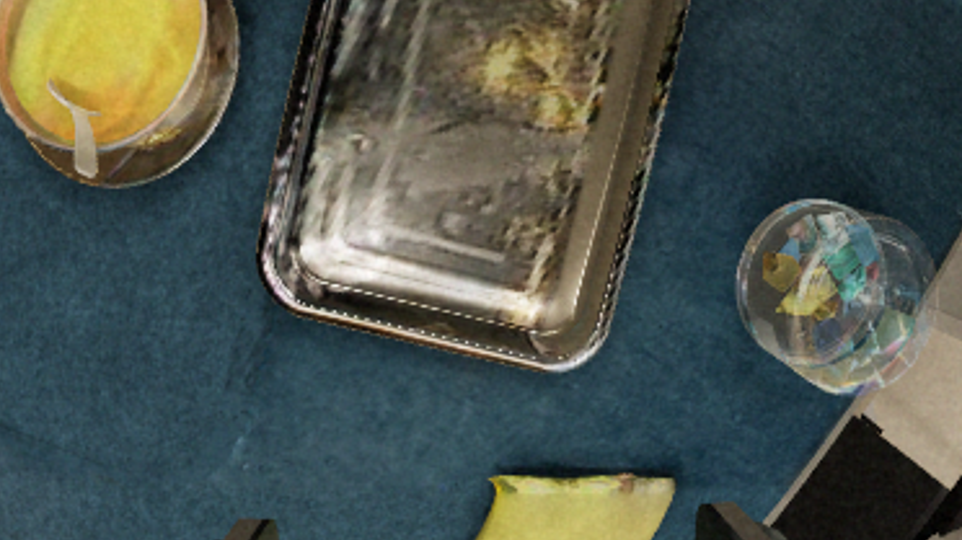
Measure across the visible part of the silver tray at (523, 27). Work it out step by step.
Real size ≈ 19.2 cm
Opposite edges: (294, 65), (653, 154)
Size in the image = √((653 - 294)² + (154 - 65)²) = 370 px
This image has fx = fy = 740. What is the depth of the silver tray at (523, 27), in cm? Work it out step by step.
Depth = focal length × real size / size in the image = 740 × 19.2 / 370 = 38.4 cm
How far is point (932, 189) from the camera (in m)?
0.40
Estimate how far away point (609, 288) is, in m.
0.39
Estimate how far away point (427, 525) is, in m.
0.45
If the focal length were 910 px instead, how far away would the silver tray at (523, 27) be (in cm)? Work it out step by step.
Depth = focal length × real size / size in the image = 910 × 19.2 / 370 = 47.2 cm
